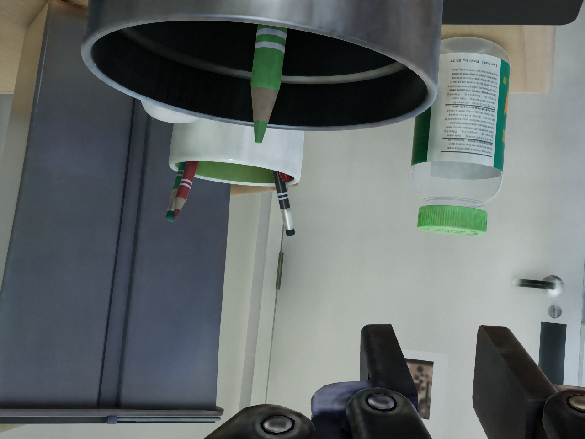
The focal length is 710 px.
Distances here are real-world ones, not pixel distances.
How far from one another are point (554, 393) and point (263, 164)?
30.4 centimetres

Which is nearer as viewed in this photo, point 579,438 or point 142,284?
point 579,438

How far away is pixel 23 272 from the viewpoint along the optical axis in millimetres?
585

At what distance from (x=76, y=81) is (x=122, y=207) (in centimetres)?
11.8

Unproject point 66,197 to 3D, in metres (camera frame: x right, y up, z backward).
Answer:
(-0.195, 0.019, -0.608)

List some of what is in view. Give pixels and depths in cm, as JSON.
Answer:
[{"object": "red pencil", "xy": [182, 198], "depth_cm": 41.7}, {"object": "writing utensil", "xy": [282, 199], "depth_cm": 47.5}, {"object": "green white pencil", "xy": [268, 54], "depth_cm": 16.0}]

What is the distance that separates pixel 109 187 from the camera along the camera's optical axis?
0.629 m

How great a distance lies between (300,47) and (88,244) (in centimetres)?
46.1

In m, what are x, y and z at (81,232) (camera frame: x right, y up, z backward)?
(-0.184, -0.012, -0.613)

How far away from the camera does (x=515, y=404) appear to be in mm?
137

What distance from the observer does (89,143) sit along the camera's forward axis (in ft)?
2.042

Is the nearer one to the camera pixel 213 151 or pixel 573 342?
pixel 213 151

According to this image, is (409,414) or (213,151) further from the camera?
(213,151)

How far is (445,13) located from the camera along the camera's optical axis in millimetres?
539

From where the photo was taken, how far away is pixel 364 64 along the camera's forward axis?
7.38 inches

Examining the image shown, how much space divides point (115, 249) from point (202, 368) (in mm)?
140

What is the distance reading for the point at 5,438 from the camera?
4.216 feet

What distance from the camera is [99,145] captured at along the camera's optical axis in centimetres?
62.7
